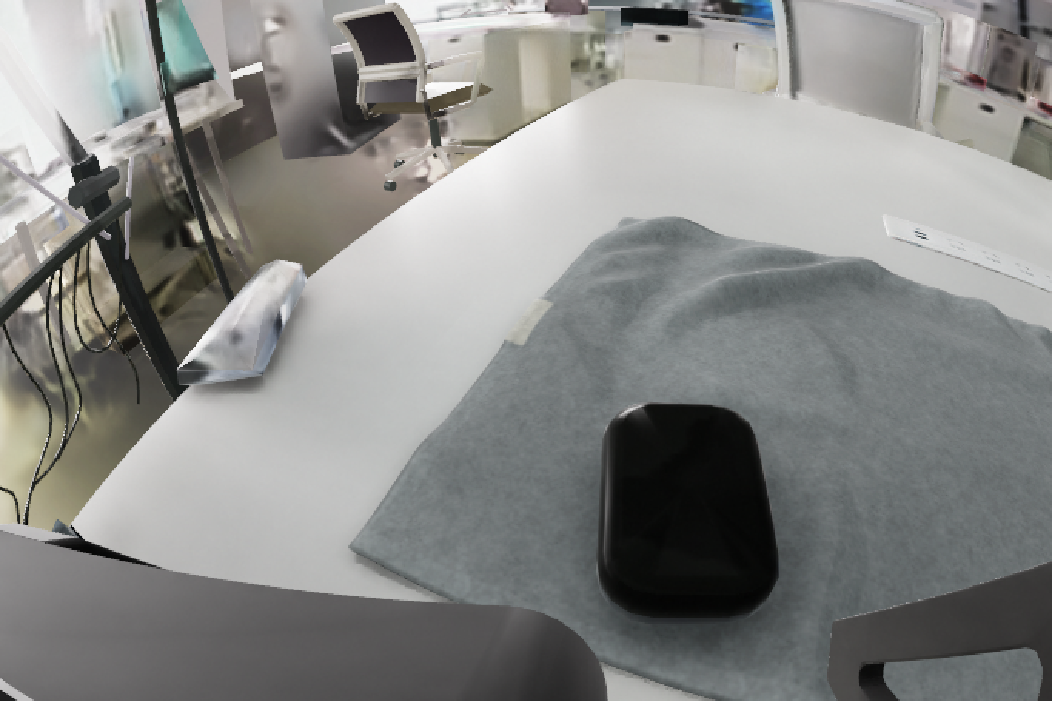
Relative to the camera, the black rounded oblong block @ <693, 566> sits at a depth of seven inches.
